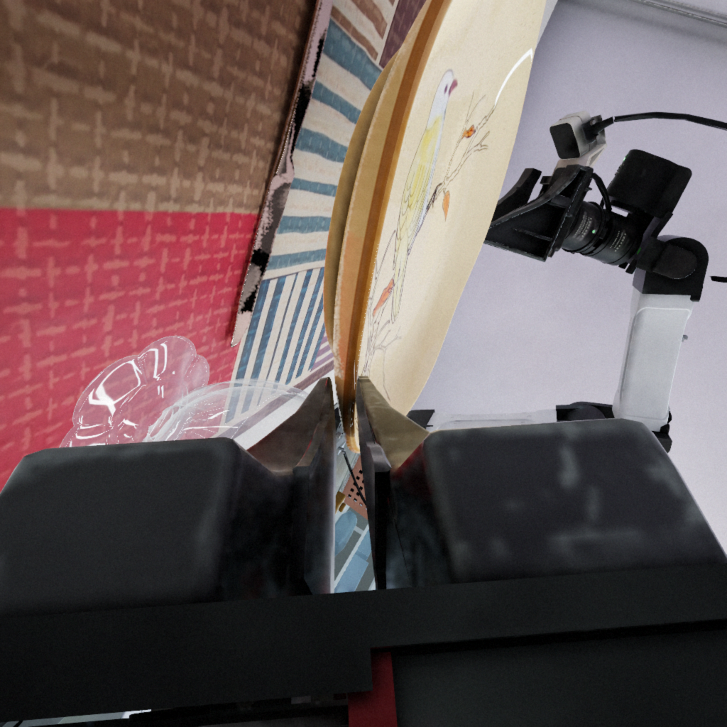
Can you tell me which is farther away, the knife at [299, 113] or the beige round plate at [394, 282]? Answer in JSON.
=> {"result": "knife"}
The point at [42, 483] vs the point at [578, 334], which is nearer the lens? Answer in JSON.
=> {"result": "point at [42, 483]"}
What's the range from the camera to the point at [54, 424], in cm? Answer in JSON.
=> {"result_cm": 18.3}
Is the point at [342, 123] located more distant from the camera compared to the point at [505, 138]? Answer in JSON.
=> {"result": true}
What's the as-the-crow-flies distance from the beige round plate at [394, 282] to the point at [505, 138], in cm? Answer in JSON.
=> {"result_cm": 11.8}
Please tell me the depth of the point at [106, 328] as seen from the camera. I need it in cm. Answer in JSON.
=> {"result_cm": 18.4}
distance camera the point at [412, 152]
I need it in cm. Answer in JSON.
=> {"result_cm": 14.6}
